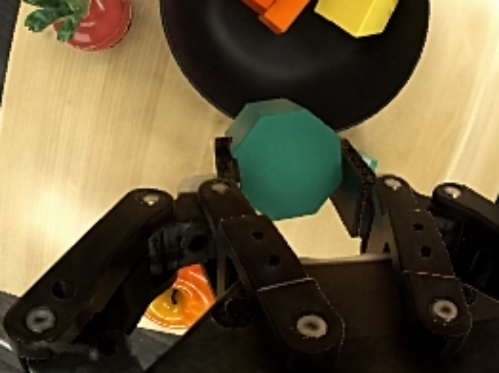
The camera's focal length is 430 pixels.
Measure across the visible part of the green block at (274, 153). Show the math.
Real size ≈ 4.6 cm
Endpoints: (234, 121), (328, 197)
Apparent size = √((328 - 234)² + (197 - 121)²) = 121 px
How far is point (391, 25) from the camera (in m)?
0.277
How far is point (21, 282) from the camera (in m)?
0.339
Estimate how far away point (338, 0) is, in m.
0.265
